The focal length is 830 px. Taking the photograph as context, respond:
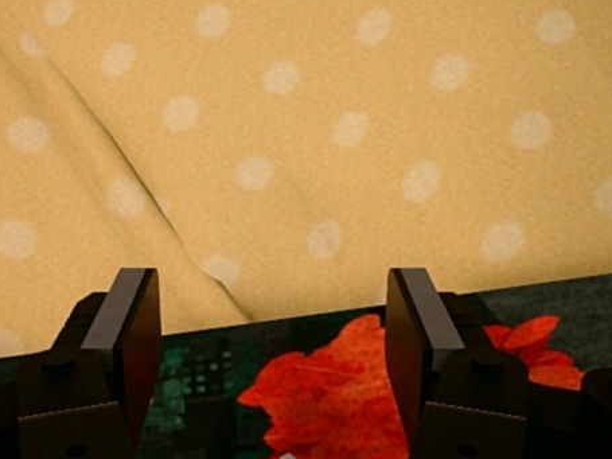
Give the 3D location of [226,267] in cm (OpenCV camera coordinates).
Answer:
(-2.2, 1.1, 23.5)

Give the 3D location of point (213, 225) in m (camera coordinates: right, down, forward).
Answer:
(-0.027, -0.001, 0.240)

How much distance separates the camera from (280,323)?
216mm

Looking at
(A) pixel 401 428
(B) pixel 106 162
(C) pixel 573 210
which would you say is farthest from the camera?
(B) pixel 106 162

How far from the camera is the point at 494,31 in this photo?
0.244 meters

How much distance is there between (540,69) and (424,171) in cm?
4.4

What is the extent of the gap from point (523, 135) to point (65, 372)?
0.513ft

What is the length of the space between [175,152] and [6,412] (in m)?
0.141

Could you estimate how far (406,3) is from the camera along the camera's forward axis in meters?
0.252

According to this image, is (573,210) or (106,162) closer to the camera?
(573,210)

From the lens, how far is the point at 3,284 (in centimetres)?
23.8

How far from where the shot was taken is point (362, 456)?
0.657 ft

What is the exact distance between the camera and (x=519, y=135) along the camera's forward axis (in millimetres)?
234

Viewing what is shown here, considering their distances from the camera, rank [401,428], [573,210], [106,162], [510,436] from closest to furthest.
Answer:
1. [510,436]
2. [401,428]
3. [573,210]
4. [106,162]

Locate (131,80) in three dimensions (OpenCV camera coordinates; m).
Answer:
(-0.055, -0.047, 0.259)

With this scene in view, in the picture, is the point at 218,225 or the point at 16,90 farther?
the point at 16,90

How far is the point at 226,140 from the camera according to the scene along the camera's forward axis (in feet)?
0.819

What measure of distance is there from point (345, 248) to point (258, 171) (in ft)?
0.113

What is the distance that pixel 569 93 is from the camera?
23.7 centimetres

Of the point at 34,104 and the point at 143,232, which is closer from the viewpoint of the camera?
the point at 143,232

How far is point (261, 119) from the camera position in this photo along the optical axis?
0.252 metres

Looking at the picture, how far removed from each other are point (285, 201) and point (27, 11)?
0.114 metres
